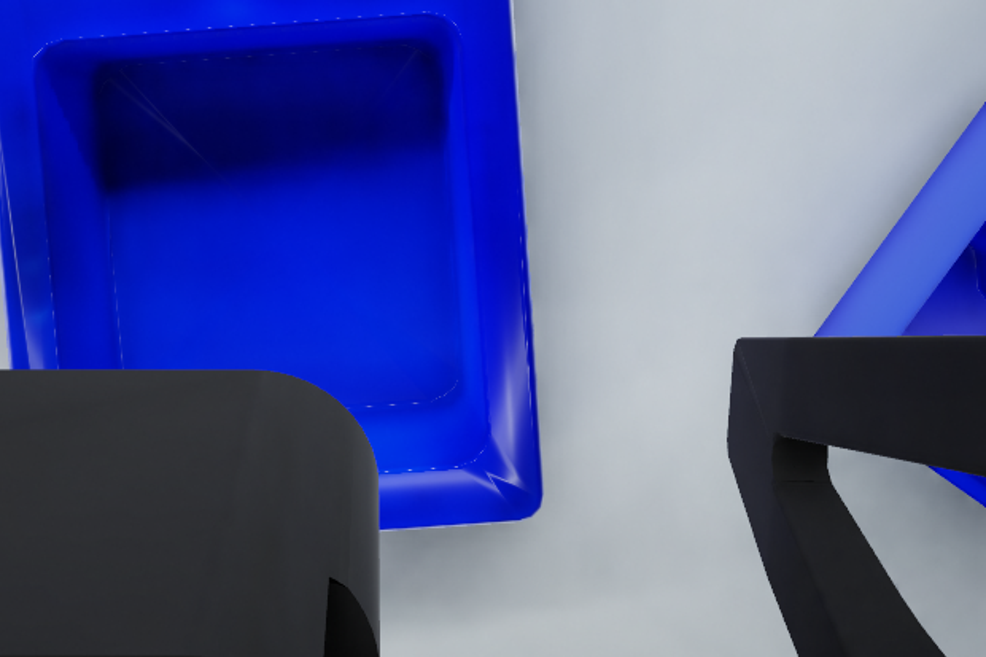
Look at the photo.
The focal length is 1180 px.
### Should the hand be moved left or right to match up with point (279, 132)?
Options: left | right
left

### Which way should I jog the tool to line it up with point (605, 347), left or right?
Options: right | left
right

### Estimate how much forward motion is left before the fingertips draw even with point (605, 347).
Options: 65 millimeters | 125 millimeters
65 millimeters

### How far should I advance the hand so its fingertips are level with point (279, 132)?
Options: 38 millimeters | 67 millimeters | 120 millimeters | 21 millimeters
67 millimeters

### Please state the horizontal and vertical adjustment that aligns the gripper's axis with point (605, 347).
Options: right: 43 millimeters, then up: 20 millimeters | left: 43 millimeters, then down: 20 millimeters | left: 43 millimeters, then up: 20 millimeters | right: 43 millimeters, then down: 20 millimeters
right: 43 millimeters, then down: 20 millimeters

